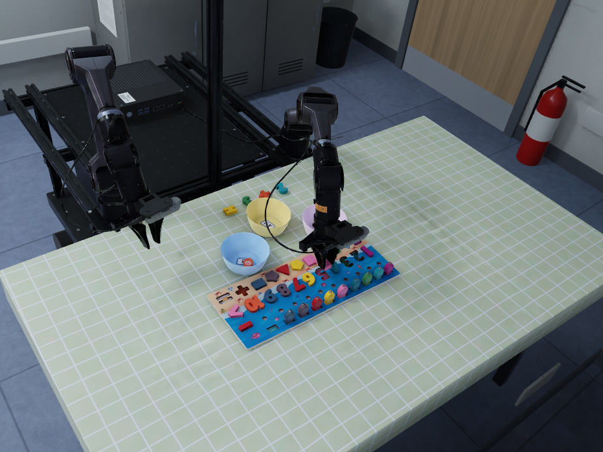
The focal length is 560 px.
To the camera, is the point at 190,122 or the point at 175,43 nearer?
the point at 190,122

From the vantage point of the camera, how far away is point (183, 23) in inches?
111.97

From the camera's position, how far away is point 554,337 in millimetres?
2301

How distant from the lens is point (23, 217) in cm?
249.7

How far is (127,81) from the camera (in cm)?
193.3

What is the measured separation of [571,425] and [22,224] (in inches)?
91.91

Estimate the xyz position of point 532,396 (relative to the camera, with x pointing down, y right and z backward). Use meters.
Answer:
(0.633, 0.856, -2.079)

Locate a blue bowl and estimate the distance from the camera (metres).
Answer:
(259,246), 1.420 metres

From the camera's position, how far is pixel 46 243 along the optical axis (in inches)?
94.41

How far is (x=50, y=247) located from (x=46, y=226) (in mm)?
138

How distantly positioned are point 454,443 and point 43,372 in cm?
142.6

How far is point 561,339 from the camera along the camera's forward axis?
7.537ft

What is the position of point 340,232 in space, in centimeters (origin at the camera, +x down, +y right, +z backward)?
(1.3, 8.6, -124.2)

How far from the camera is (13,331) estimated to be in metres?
2.062

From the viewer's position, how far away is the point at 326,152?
4.111 feet

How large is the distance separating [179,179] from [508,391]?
141.8 centimetres

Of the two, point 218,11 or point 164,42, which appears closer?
point 218,11

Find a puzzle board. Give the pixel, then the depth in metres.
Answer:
(357, 263), 1.429 metres

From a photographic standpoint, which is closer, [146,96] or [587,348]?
[146,96]
